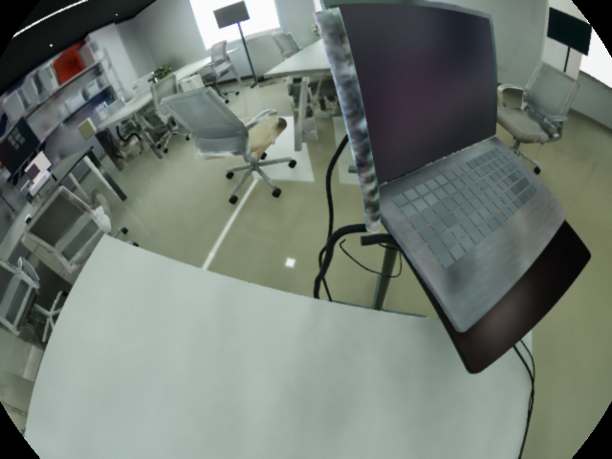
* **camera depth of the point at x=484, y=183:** 27.5 cm.
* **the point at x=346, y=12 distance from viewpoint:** 16.4 cm.
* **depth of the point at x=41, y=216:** 81.2 cm.
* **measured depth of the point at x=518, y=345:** 26.2 cm.
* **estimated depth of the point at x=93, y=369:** 34.5 cm.
